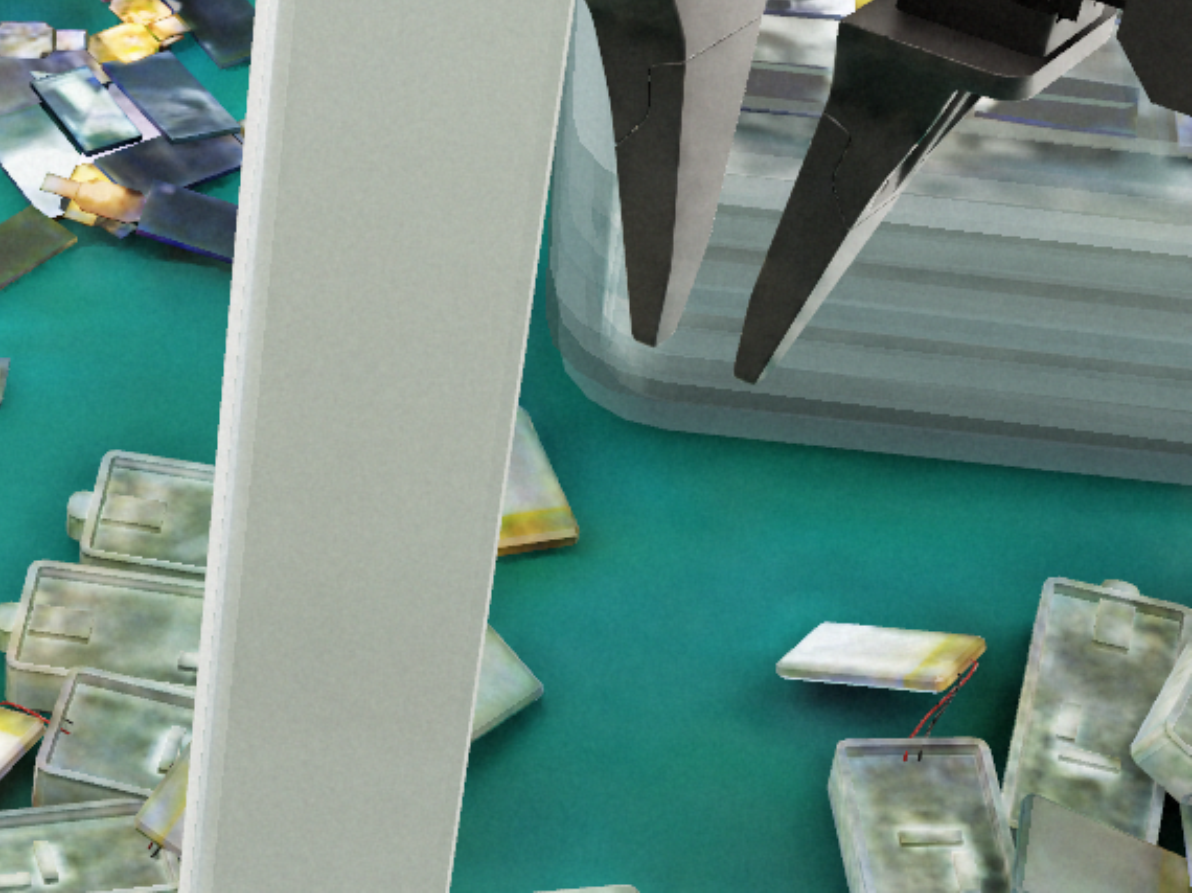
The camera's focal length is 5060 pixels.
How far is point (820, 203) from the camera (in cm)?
78.2
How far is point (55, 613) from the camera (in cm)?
84.2
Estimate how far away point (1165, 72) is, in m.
0.734
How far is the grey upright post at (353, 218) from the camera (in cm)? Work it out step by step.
Actual size ≈ 4.0 cm
Opposite edges: (238, 208), (541, 235)
Size in pixels = √((541 - 238)² + (235 - 208)²) = 304 px
Distance = focal length × actual size / size in pixels = 5060 × 4.0 / 304 = 66.6 cm
